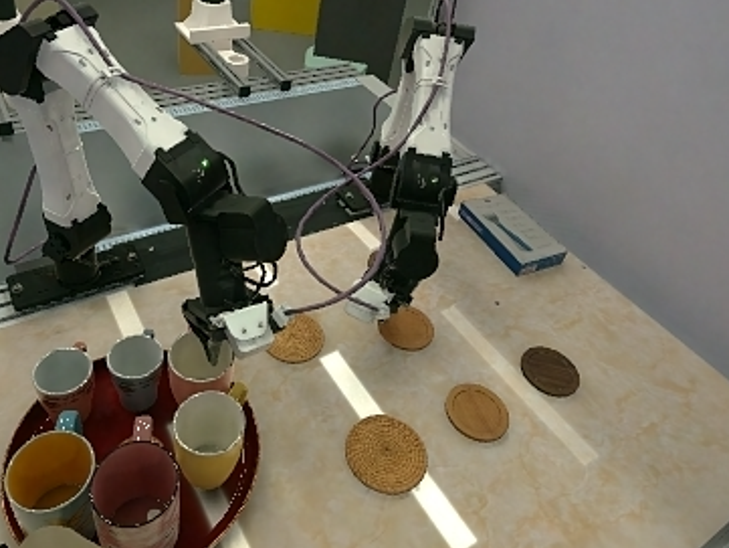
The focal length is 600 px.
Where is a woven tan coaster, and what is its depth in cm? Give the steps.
Location: (388, 466)
Edges: (345, 441), (425, 468)
Size in the image = √((425 - 345)² + (468 - 441)²) = 84 px
Actual size ≈ 10.9 cm
Depth = focal length · actual size / size in the image = 600 · 10.9 / 84 = 77.9 cm
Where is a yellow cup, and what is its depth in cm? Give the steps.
Location: (219, 429)
Edges: (205, 489), (212, 390)
Size in the image = √((212 - 205)² + (489 - 390)²) = 99 px
Actual size ≈ 11.2 cm
Depth = focal length · actual size / size in the image = 600 · 11.2 / 99 = 67.9 cm
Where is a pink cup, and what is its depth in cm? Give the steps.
Location: (124, 520)
Edges: (89, 495), (179, 495)
Size in the image = 179 - 89 = 90 px
Actual size ≈ 9.3 cm
Depth = focal length · actual size / size in the image = 600 · 9.3 / 90 = 62.0 cm
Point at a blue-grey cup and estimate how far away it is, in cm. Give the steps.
Location: (138, 371)
Edges: (128, 336), (151, 406)
Size in the image = √((151 - 128)² + (406 - 336)²) = 74 px
Actual size ≈ 9.9 cm
Depth = focal length · actual size / size in the image = 600 · 9.9 / 74 = 80.3 cm
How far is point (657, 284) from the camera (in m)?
1.104
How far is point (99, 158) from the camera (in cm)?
123.4
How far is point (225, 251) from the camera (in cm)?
66.6
